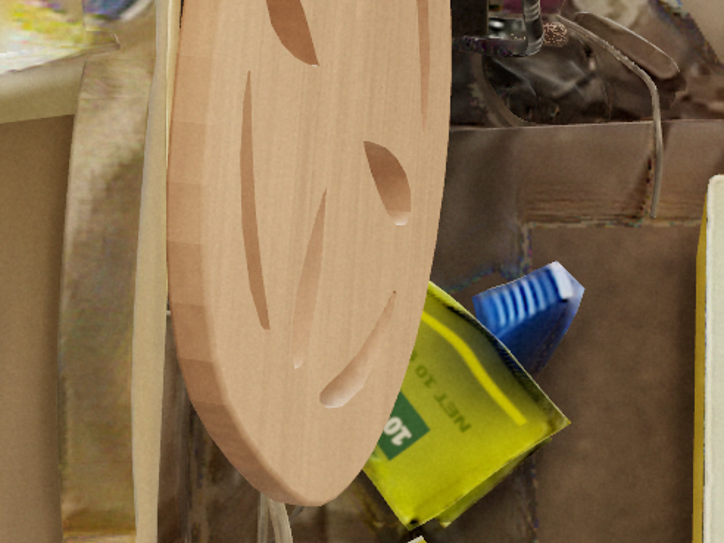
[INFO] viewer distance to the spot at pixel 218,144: 21.8 inches
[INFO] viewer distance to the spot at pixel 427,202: 26.8 inches
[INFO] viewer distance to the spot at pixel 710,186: 34.7 inches
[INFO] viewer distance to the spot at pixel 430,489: 35.3 inches
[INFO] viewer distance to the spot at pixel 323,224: 24.2 inches
